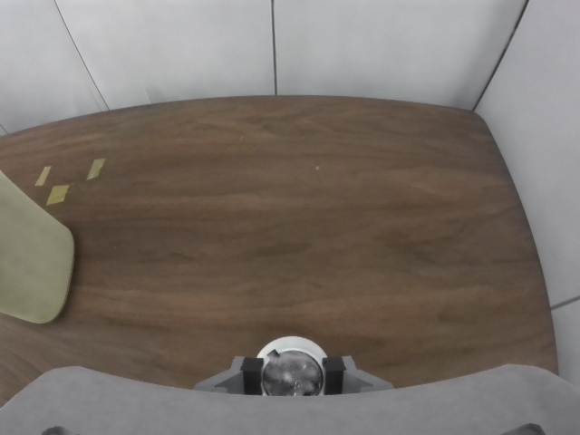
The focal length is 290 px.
Operator: Which one is closer up, point (x=197, y=57) or point (x=20, y=264)? Tell me briefly.
Robot: Going with point (x=20, y=264).
Operator: Work out how far point (x=485, y=72) is from the camera's viewpoint. (in inches) Tell me briefly.
Robot: 15.7 inches or so.
Operator: Is it the case that point (x=403, y=177) lies farther from the camera than point (x=122, y=331)? Answer yes or no.
Robot: Yes
Operator: does point (x=19, y=178) sit further than 6.2 inches away from the lens
Answer yes or no.
Robot: Yes
Operator: Where along the depth axis is point (x=100, y=315), counting from the camera (inches)? Tell me briefly.
Robot: 11.1 inches, roughly.
